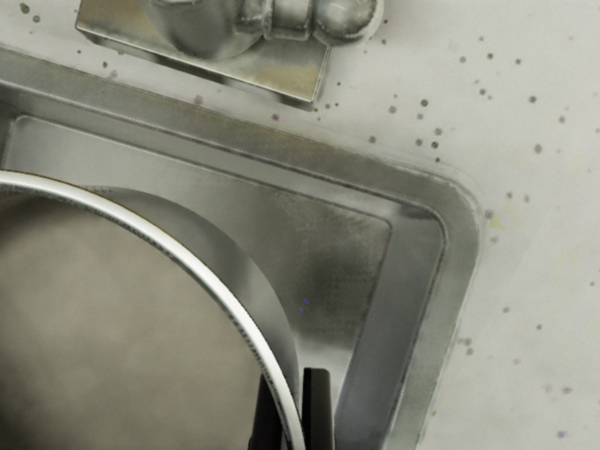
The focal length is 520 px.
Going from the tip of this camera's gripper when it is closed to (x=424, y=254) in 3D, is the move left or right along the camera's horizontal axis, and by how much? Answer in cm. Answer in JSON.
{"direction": "right", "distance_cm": 5.5}

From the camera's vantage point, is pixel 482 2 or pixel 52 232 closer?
pixel 52 232

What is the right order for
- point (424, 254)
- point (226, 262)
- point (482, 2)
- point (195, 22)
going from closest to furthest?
point (226, 262), point (195, 22), point (482, 2), point (424, 254)

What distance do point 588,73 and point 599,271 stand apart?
80mm

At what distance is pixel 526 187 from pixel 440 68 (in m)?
0.059

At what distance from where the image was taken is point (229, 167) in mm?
253

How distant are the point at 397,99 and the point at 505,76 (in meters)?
0.044

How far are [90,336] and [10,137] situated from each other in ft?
0.518

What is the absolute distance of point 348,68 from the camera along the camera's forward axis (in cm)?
20.3

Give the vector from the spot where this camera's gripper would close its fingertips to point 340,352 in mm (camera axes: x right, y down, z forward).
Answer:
(23, 24, 146)

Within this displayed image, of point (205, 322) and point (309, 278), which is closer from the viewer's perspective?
point (205, 322)

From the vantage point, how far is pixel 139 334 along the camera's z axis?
0.539 ft

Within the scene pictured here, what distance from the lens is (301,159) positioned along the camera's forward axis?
20.4 cm

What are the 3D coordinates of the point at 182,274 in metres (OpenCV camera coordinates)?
(-0.036, 0.015, 0.161)

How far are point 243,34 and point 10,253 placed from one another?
0.099 meters

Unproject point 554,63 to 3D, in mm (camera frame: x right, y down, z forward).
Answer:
(101, -64, 202)

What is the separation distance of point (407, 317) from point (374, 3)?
0.426 feet

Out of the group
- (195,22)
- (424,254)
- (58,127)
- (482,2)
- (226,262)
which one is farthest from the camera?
(58,127)

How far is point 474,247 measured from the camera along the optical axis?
0.677ft

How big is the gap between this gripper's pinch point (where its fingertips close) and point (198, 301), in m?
0.047

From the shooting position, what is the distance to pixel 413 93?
0.668ft

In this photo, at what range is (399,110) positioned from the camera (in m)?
0.204

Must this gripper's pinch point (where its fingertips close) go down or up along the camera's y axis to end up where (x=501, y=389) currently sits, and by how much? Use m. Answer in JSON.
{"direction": "down", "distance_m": 0.023}

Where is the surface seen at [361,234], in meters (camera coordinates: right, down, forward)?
(0.033, 0.005, 0.273)

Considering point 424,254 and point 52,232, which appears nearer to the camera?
point 52,232

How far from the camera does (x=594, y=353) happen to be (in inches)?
8.34

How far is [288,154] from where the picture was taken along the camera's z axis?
0.669 feet
